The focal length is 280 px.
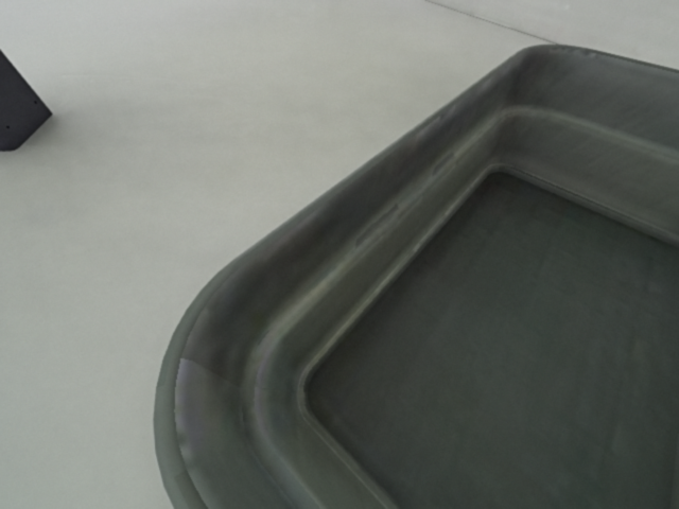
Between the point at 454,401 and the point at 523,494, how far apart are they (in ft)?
0.074

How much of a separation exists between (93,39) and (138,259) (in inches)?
10.33

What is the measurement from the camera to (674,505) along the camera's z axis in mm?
64

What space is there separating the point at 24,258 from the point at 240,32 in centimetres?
25.6

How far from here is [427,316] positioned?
9.1 cm

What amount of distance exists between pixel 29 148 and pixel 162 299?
0.132 m

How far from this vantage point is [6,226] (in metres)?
0.113

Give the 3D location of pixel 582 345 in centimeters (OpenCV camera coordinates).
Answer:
(7.5, 2.8, 8.6)

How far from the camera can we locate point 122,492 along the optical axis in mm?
66

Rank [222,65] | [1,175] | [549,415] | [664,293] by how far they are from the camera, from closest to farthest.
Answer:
[549,415] → [664,293] → [1,175] → [222,65]

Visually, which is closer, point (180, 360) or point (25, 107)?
point (180, 360)

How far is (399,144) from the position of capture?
0.213ft

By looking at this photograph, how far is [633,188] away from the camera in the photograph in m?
0.112

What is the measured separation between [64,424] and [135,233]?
0.067 m

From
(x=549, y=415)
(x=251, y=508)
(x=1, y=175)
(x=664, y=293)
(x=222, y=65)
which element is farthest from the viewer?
(x=222, y=65)

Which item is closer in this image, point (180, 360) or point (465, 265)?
point (180, 360)

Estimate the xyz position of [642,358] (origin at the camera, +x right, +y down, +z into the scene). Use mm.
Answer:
(92, 32, 84)

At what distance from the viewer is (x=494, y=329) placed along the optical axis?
3.49 inches

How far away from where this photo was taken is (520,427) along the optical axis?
73 millimetres

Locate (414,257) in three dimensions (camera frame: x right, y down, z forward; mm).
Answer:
(28, 1, 103)

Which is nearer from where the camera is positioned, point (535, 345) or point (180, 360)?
point (180, 360)

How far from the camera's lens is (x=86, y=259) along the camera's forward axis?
0.343 feet

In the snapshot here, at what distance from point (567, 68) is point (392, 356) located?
0.425ft
